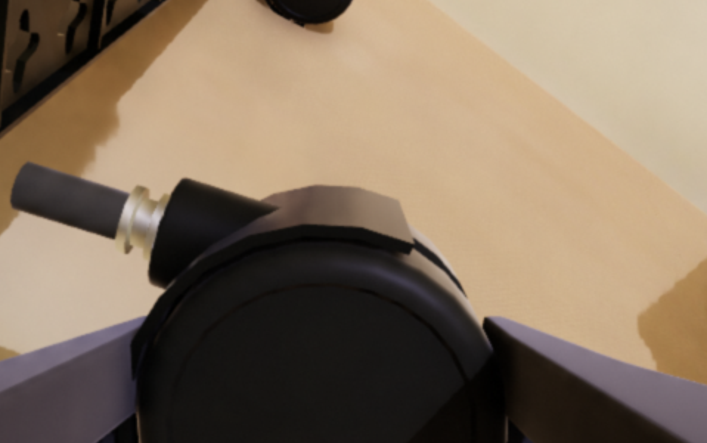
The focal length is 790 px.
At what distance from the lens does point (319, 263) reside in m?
0.086

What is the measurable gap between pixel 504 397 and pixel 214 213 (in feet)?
0.134

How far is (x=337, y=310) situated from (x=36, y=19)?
99 millimetres

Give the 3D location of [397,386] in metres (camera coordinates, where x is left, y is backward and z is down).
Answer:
(-0.005, -0.089, 0.019)

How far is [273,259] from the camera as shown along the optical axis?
0.284 ft

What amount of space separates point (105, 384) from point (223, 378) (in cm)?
1.3

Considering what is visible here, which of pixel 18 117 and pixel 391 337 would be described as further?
pixel 18 117

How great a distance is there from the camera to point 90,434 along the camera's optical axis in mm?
78

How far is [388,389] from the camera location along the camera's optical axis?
0.291 ft

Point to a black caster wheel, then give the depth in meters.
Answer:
[253,332], 0.088 meters

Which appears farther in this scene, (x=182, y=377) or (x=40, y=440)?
(x=182, y=377)

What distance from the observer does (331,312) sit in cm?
8.7

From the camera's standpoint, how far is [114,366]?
3.32 inches

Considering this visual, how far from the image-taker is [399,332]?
0.088 metres

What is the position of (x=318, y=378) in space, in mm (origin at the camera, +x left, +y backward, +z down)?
(4, -88, 18)

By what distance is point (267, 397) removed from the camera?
89 mm
